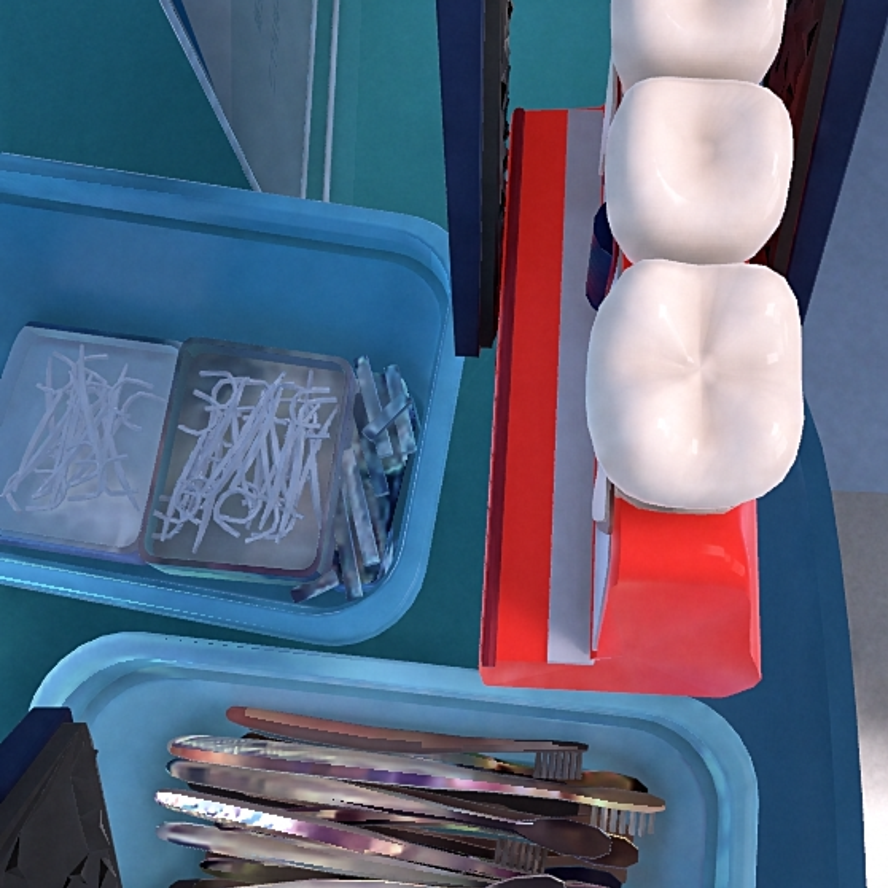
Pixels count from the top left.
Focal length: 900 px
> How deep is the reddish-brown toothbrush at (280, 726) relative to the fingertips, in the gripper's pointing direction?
20.5 centimeters
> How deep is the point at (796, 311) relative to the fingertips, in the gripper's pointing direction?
1.3 centimeters
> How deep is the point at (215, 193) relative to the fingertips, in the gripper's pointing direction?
28.6 centimeters
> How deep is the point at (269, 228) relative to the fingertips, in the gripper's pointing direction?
29.2 centimeters
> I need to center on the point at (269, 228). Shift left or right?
left
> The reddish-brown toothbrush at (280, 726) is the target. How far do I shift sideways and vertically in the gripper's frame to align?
left: 8.7 centimeters; down: 13.8 centimeters
